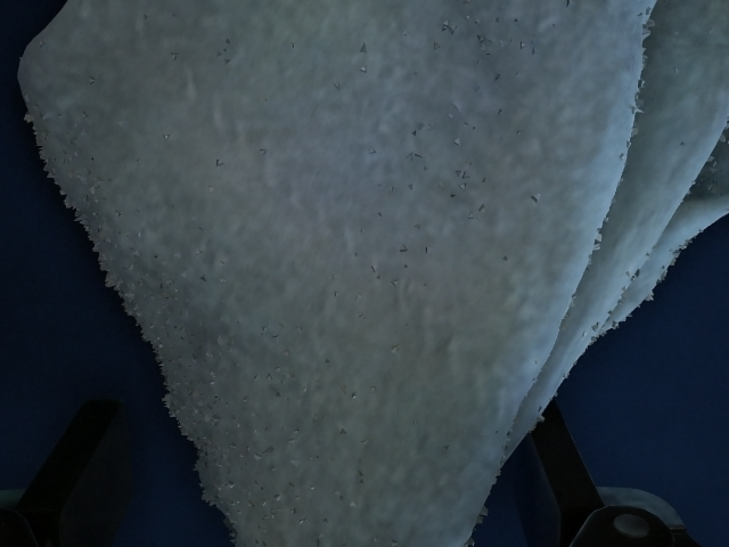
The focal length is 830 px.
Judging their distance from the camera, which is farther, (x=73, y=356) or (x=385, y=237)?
(x=73, y=356)

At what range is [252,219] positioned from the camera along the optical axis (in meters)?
0.12

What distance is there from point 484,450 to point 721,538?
3.18 inches

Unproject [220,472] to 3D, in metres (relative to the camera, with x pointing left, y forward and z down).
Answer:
(0.025, 0.144, 0.035)

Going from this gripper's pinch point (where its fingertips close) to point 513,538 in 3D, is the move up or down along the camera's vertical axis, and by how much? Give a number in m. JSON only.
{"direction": "down", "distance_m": 0.027}

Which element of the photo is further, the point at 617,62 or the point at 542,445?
the point at 542,445

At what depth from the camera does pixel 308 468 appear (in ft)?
0.43

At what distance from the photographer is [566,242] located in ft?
0.39

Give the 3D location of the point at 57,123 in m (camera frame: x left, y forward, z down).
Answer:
(0.048, 0.129, -0.023)

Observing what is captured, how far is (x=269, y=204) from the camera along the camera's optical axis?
0.407 ft

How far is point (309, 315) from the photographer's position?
0.12 meters

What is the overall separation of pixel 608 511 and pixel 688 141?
6.1 centimetres

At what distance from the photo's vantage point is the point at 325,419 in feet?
0.42

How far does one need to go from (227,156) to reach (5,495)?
0.06 metres

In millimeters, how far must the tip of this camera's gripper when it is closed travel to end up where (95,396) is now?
46

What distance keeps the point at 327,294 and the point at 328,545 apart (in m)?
0.04

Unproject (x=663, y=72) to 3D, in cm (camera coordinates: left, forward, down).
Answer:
(-4.9, 13.5, -3.3)

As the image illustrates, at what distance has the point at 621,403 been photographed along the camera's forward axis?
16.6 cm

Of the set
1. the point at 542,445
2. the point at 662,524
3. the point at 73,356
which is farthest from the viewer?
the point at 73,356

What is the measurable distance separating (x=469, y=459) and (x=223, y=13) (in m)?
0.08

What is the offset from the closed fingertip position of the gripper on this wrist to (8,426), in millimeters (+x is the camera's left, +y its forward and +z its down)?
(65, 3, 2)

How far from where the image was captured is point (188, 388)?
14.3 cm

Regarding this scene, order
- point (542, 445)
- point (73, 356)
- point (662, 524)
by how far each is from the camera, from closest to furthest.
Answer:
point (662, 524)
point (542, 445)
point (73, 356)

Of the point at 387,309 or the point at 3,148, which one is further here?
the point at 3,148

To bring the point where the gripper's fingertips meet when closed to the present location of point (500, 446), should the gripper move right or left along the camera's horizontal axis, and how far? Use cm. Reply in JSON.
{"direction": "right", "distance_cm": 2.9}

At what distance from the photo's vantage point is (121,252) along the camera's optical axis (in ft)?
0.44

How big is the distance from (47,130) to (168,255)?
0.03 m
